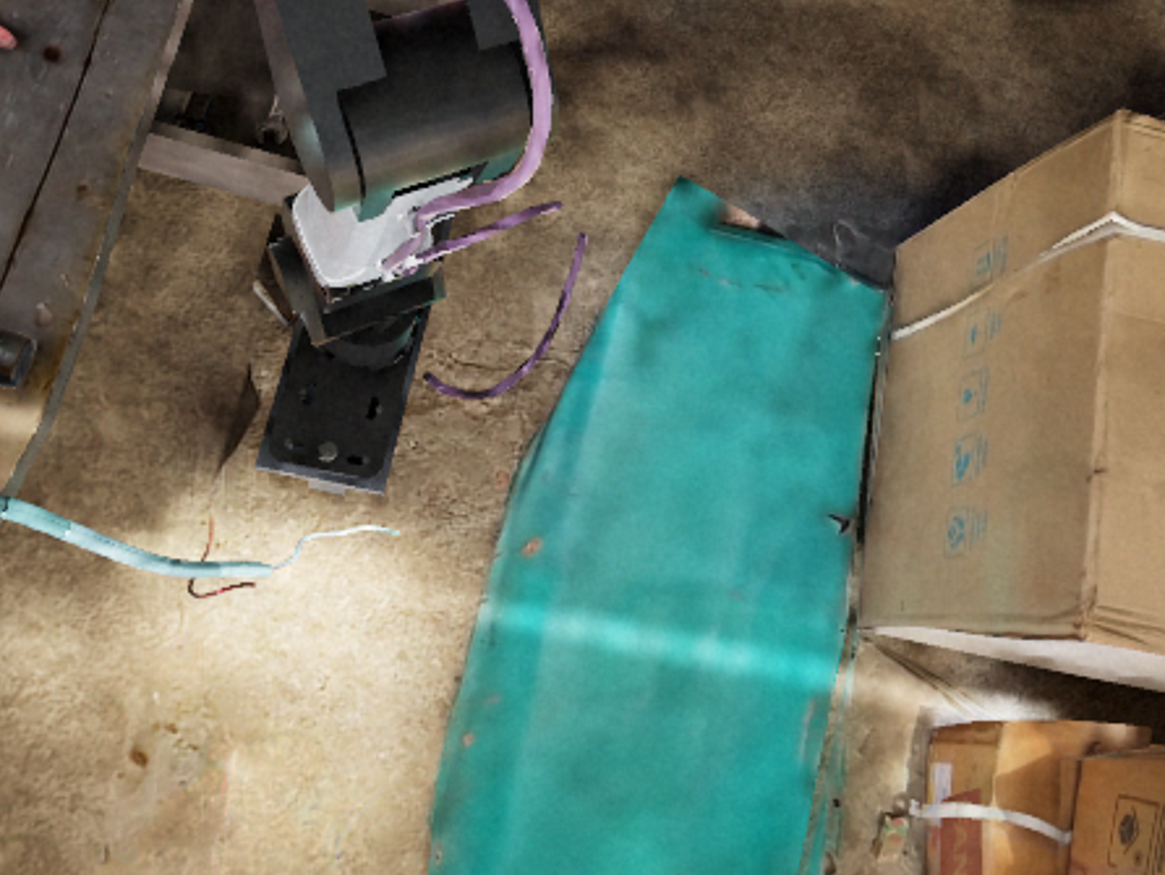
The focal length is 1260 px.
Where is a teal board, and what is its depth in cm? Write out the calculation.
Location: (735, 366)
Opposite edges: (494, 549), (848, 618)
Size in pixels = √((848 - 494)² + (618 - 549)²) = 361 px
Actual size ≈ 45.4 cm
Distance = focal length × actual size / size in pixels = 1260 × 45.4 / 361 = 158.5 cm
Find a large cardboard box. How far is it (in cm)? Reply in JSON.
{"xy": [1161, 374], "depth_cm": 124.2}
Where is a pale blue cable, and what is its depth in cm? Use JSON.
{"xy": [186, 568], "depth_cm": 82.0}
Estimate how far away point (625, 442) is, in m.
1.562
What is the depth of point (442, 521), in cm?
154.1
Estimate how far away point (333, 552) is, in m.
1.491
